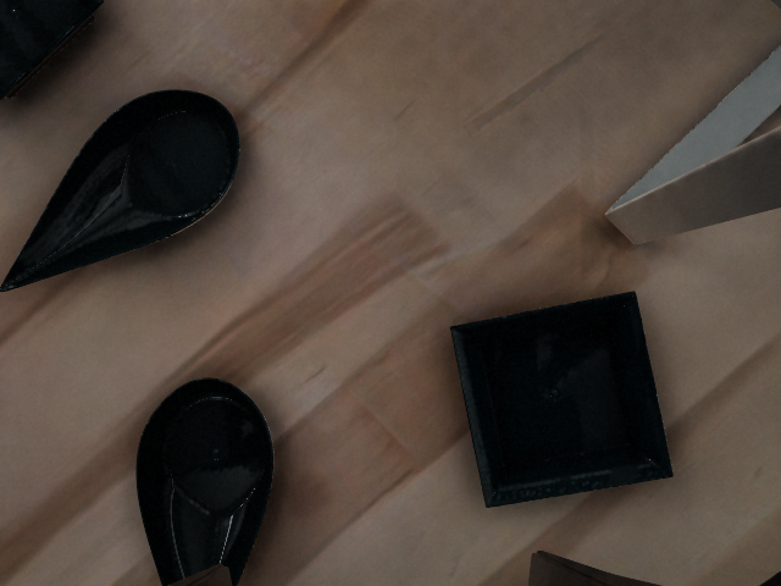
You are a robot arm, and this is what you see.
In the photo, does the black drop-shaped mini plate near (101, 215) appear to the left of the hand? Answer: yes
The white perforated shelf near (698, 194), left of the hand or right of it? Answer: right
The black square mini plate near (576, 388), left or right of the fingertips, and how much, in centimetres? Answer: 7.0 cm to the right
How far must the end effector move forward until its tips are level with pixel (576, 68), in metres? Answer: about 0.126 m
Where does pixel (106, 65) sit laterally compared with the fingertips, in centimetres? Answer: 10.0 cm to the left
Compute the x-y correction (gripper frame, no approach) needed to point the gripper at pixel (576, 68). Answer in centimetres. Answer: 7.3 cm to the right, then 10.1 cm up
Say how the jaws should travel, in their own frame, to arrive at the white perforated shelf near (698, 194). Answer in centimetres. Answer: 7.6 cm to the right, then 8.4 cm up, then 3.3 cm forward
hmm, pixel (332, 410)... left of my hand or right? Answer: left
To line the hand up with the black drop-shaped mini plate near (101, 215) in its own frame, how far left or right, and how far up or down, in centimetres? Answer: 10.0 cm to the left, then 5.2 cm up
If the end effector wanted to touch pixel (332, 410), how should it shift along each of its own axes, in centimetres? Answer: 1.6 cm to the left, then 1.2 cm down, then 8.0 cm forward
